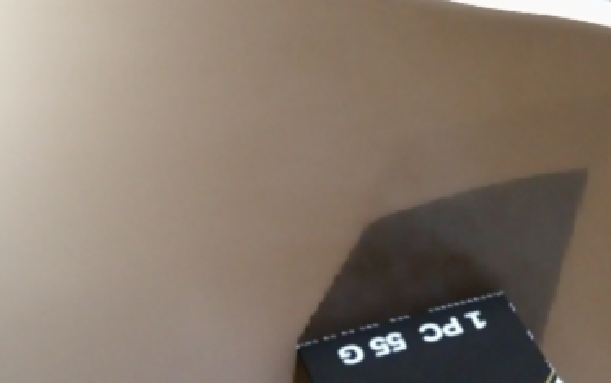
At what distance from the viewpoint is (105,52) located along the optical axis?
0.448 feet

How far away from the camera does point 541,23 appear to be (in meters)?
0.158

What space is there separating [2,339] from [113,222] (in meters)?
0.024

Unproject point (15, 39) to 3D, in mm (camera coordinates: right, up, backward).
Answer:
(-32, 17, -131)

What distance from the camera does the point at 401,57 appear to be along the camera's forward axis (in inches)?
6.02

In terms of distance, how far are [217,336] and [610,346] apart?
0.272ft

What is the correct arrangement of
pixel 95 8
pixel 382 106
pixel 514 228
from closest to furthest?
pixel 95 8 → pixel 382 106 → pixel 514 228

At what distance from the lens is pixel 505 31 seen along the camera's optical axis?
156 mm

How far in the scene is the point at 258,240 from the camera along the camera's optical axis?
0.167 m

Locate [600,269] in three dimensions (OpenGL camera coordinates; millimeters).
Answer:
(51, -14, -202)

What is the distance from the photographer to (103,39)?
0.135m

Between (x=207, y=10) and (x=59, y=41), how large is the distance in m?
0.017

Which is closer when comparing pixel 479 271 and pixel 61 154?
pixel 61 154

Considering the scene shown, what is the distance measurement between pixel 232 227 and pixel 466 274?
0.149 ft

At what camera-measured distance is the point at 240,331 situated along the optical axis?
0.179 metres

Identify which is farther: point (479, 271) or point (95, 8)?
point (479, 271)

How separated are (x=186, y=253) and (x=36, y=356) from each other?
26mm

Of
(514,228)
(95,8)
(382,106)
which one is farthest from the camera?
(514,228)

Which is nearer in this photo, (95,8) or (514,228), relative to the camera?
(95,8)

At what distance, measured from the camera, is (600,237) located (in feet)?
0.642

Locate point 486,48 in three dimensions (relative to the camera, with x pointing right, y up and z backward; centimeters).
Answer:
(2.4, 1.9, -15.7)

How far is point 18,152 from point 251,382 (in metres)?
0.064

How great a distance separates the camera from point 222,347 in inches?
7.10
